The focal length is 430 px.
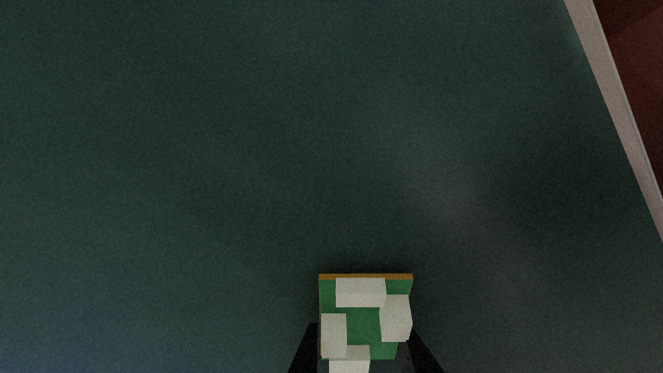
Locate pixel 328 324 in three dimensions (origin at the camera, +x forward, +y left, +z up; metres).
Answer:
(0.077, 0.001, -0.024)

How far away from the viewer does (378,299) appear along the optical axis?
7.0cm

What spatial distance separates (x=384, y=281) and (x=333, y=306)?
1.2cm

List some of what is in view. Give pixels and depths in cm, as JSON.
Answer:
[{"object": "small green circuit board", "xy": [379, 314], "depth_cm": 7.8}]

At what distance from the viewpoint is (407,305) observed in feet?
0.238

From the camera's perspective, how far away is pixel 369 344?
8.6 centimetres

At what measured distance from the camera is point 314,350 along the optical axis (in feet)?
0.232

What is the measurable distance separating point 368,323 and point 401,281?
0.014 m

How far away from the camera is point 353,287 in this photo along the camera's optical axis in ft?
0.227

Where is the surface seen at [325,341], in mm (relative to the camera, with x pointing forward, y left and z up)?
(74, 1, -27)

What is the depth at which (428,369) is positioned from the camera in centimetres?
6.6

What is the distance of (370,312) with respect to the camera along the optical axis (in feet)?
0.256

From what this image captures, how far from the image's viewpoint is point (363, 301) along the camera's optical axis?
7.0 centimetres
